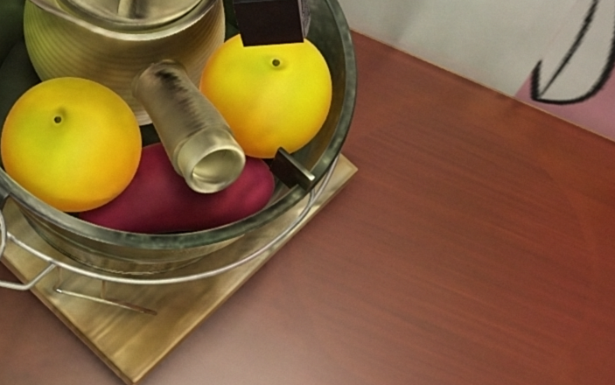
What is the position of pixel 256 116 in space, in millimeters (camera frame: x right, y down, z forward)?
(-28, -41, 644)

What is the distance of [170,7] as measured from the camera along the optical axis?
2.026 ft

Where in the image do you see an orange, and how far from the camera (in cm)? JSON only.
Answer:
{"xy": [42, 152], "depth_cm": 60.1}

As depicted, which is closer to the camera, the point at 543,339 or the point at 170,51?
the point at 170,51

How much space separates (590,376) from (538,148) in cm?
17.2

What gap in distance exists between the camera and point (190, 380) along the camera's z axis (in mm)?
743

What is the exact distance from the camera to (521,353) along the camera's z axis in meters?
0.801

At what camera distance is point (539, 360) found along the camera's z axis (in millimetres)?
801

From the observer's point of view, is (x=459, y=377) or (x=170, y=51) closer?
(x=170, y=51)

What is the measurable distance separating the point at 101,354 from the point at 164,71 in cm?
18.9

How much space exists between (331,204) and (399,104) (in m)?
0.099

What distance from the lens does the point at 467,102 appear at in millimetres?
876

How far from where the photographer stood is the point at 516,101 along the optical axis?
34.86 inches

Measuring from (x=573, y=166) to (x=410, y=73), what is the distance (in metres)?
0.136

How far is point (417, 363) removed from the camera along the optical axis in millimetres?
781

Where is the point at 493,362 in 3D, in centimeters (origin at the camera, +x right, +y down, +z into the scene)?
(12.4, 11.4, 79.3)

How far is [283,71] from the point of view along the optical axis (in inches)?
25.55
